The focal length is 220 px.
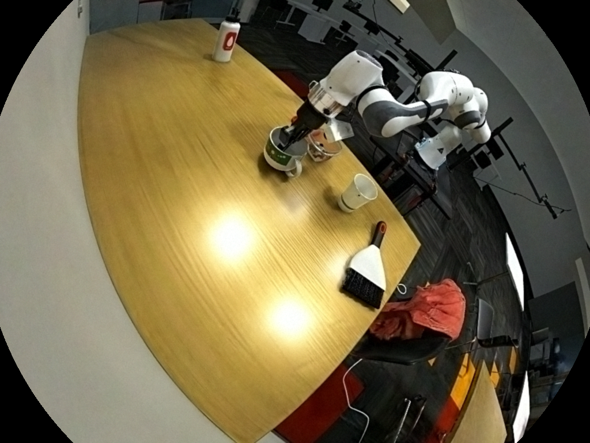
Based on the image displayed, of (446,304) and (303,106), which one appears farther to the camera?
(446,304)

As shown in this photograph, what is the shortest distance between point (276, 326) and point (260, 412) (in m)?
0.207

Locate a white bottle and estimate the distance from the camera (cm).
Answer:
[225, 37], 68.7 cm

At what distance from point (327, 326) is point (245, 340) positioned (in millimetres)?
202

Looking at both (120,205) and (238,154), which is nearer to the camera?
(120,205)

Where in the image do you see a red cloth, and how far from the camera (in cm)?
(441, 307), 63.2 cm

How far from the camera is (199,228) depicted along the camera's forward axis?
45.8 centimetres

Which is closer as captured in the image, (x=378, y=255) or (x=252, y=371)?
(x=252, y=371)

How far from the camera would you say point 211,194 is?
506mm

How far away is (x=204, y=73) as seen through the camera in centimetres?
71.5

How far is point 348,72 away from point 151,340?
67.0 cm

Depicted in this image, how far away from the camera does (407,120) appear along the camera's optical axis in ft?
1.347

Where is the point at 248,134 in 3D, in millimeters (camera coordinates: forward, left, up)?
(650, 150, 283)

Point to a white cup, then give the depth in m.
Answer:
(361, 184), 0.648 m

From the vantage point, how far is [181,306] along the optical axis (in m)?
0.370

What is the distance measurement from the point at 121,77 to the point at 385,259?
1234 mm

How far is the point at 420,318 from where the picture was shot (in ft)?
2.065

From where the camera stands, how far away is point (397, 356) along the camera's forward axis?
1.815 feet

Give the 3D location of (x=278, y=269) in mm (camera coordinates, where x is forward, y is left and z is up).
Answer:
(496, 40, -111)

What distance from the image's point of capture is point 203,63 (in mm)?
749

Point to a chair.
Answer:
(503, 340)
